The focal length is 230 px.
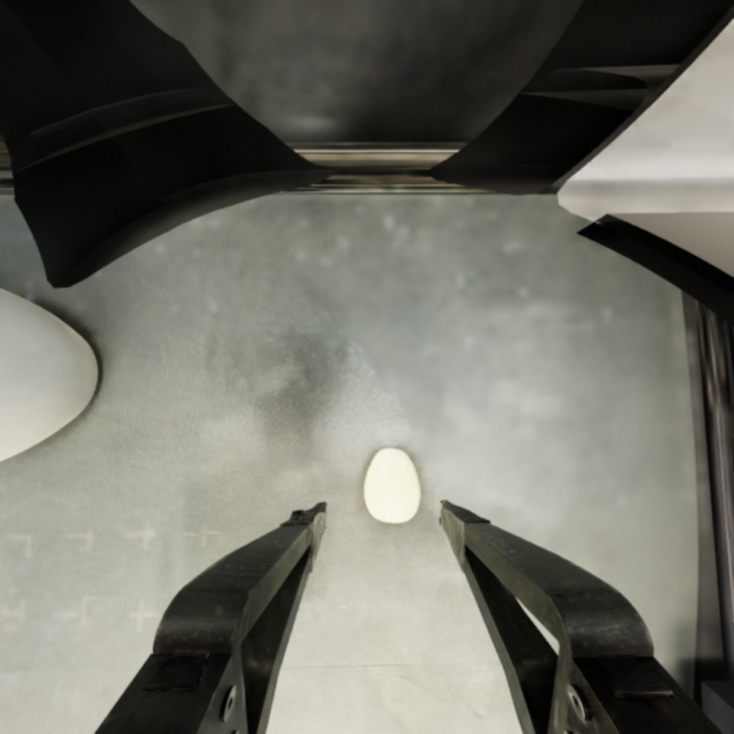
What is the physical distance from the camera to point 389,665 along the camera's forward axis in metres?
0.15

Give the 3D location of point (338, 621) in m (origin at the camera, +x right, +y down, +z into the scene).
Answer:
(-0.019, 0.173, 0.156)

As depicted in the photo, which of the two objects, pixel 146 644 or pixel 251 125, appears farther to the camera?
pixel 146 644

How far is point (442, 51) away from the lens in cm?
12.0

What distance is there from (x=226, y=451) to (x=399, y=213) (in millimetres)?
214

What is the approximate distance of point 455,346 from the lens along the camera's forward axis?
0.17 m

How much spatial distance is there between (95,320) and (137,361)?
44 mm

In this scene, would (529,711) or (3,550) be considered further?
(3,550)

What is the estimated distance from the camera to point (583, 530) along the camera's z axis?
0.523 feet

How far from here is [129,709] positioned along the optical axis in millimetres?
46

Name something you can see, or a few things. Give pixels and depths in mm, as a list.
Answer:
- small pale food morsel (401, 501): 153 mm

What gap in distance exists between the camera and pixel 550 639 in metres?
0.16

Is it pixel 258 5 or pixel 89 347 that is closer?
pixel 258 5

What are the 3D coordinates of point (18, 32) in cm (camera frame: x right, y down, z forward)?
(-1.2, -1.1, 0.8)

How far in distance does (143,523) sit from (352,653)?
6.61 inches

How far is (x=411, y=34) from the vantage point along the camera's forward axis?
0.377 ft

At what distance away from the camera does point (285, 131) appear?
0.17 metres

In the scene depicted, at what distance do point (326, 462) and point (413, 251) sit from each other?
6.50 inches
